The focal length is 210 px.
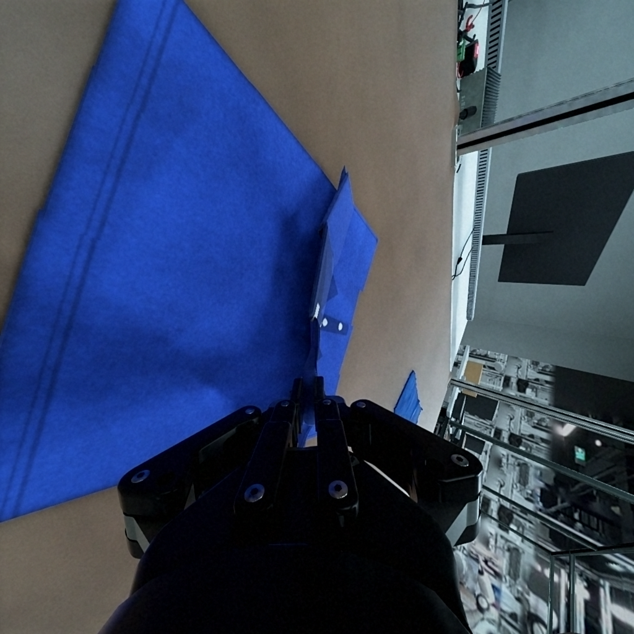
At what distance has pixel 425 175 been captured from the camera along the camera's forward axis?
0.46m

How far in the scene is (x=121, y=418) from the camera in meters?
0.13

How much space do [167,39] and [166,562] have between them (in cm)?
23.1

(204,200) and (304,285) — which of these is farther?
(304,285)

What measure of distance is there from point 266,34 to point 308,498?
0.962ft

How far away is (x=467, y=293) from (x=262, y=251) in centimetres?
153.9

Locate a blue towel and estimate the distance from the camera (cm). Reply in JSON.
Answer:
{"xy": [403, 408], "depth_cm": 61.1}

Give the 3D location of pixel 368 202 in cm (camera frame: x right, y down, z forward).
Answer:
(7.5, -16.6, 30.8)

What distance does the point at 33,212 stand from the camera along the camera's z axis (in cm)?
9.9

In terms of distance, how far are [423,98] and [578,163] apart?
3.184 ft

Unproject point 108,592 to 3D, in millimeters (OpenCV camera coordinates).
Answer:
(-144, 190, 147)

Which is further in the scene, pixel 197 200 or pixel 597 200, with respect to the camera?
pixel 597 200

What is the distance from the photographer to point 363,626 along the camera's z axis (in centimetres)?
2.6

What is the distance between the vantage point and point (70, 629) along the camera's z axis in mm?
135

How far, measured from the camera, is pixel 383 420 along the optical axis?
0.10 m

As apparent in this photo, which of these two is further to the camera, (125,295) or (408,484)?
(125,295)

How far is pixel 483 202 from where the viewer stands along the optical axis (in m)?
0.97

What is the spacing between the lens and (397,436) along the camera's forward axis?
0.303 feet
